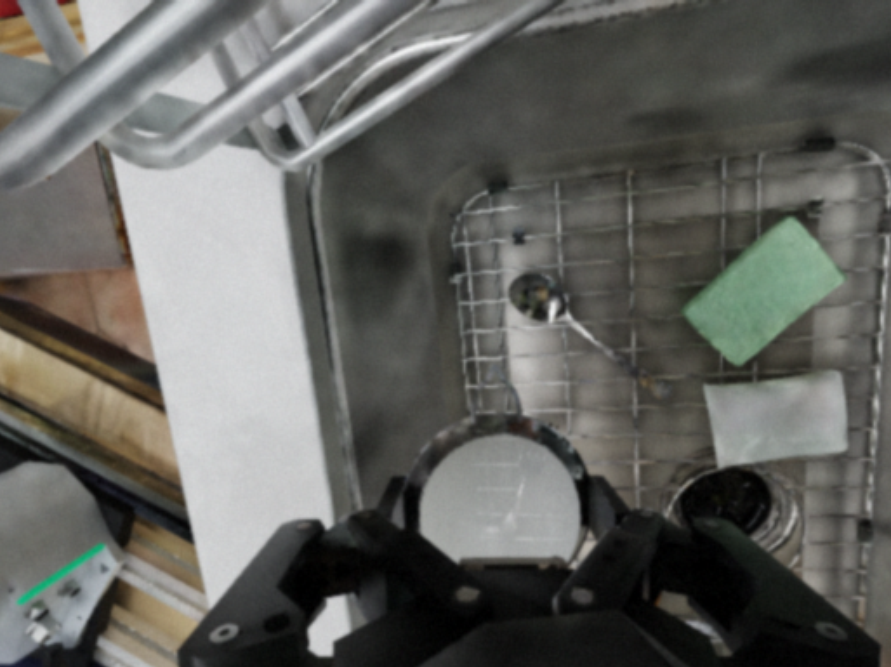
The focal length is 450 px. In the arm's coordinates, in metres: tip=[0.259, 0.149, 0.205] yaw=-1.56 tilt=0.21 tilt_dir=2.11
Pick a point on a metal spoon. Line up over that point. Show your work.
Metal spoon: pixel (534, 292)
Where the gripper would land: (526, 364)
Gap right in the picture ≈ 0.007 m
Gap up in the picture ≈ 0.073 m
Picture right, in the arm's axes = (cos(yaw), sin(yaw)) = (cos(-1.56), sin(-1.56)) = (0.011, -1.000)
Picture up, in the arm's axes = (-sin(yaw), cos(yaw)) = (1.000, 0.011)
Move = gap right × picture right + gap up × picture up = 0.007 × (0.011, -1.000) + 0.073 × (1.000, 0.011) = (0.073, -0.006) m
Target = tip + move = (0.259, 0.149) + (0.073, -0.006) = (0.332, 0.143) m
Distance to move = √(0.073² + (-0.006)²) = 0.073 m
Already lined up (within 0.02 m)? 0.073 ≥ 0.02, so no
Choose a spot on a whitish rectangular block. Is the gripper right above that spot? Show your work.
Whitish rectangular block: pixel (737, 428)
Where the gripper would land: (526, 364)
Gap right in the picture ≈ 0.182 m
Gap up in the picture ≈ -0.039 m
Picture right, in the arm's axes = (cos(yaw), sin(yaw)) = (cos(-1.56), sin(-1.56)) = (0.011, -1.000)
Picture up, in the arm's axes = (-sin(yaw), cos(yaw)) = (1.000, 0.011)
Move = gap right × picture right + gap up × picture up = 0.182 × (0.011, -1.000) + (-0.039) × (1.000, 0.011) = (-0.037, -0.182) m
Target = tip + move = (0.259, 0.149) + (-0.037, -0.182) = (0.222, -0.033) m
Distance to move = √((-0.037)² + (-0.182)²) = 0.186 m
Lined up (within 0.02 m)? 0.186 ≥ 0.02, so no
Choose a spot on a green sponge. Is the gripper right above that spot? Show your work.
Green sponge: pixel (791, 261)
Where the gripper would land: (526, 364)
Gap right in the picture ≈ 0.209 m
Gap up in the picture ≈ 0.100 m
Picture right, in the arm's axes = (cos(yaw), sin(yaw)) = (cos(-1.56), sin(-1.56)) = (0.011, -1.000)
Picture up, in the arm's axes = (-sin(yaw), cos(yaw)) = (1.000, 0.011)
Move = gap right × picture right + gap up × picture up = 0.209 × (0.011, -1.000) + 0.100 × (1.000, 0.011) = (0.102, -0.208) m
Target = tip + move = (0.259, 0.149) + (0.102, -0.208) = (0.361, -0.059) m
Distance to move = √(0.102² + (-0.208)²) = 0.232 m
Lined up (within 0.02 m)? 0.232 ≥ 0.02, so no
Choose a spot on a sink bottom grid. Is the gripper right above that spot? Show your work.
Sink bottom grid: pixel (811, 205)
Where the gripper would land: (526, 364)
Gap right in the picture ≈ 0.223 m
Gap up in the picture ≈ 0.144 m
Picture right, in the arm's axes = (cos(yaw), sin(yaw)) = (cos(-1.56), sin(-1.56)) = (0.011, -1.000)
Picture up, in the arm's axes = (-sin(yaw), cos(yaw)) = (1.000, 0.011)
Move = gap right × picture right + gap up × picture up = 0.223 × (0.011, -1.000) + 0.144 × (1.000, 0.011) = (0.146, -0.221) m
Target = tip + move = (0.259, 0.149) + (0.146, -0.221) = (0.405, -0.072) m
Distance to move = √(0.146² + (-0.221)²) = 0.265 m
Lined up (within 0.02 m)? 0.265 ≥ 0.02, so no
